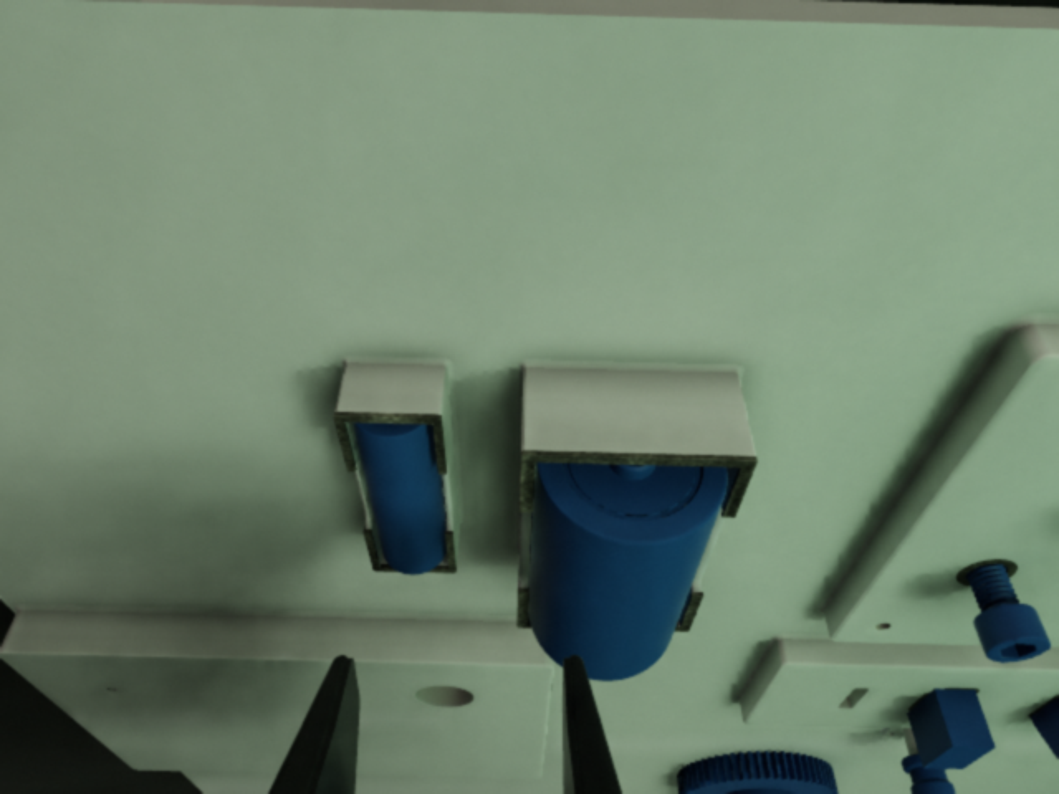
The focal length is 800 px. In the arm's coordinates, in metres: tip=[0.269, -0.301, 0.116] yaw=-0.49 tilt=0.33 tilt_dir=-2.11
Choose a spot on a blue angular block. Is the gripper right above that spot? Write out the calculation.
Blue angular block: at (950, 713)
Where the gripper would land: (476, 453)
Gap right in the picture ~ 0.132 m
Gap up in the picture ~ -0.101 m
Picture right, in the arm's axes = (cos(yaw), sin(yaw)) = (cos(-0.49), sin(-0.49)) = (0.882, -0.471)
Picture up, in the arm's axes = (-sin(yaw), cos(yaw)) = (0.471, 0.882)
Move = gap right * picture right + gap up * picture up = 0.132 * (0.882, -0.471) + (-0.101) * (0.471, 0.882) = (0.069, -0.151) m
New position = tip + move = (0.269, -0.301) + (0.069, -0.151) = (0.338, -0.452) m
Length of the move = sqrt(0.069**2 + (-0.151)**2) = 0.166 m
Lined up (within 0.02 m)? 0.166 >= 0.02, so no
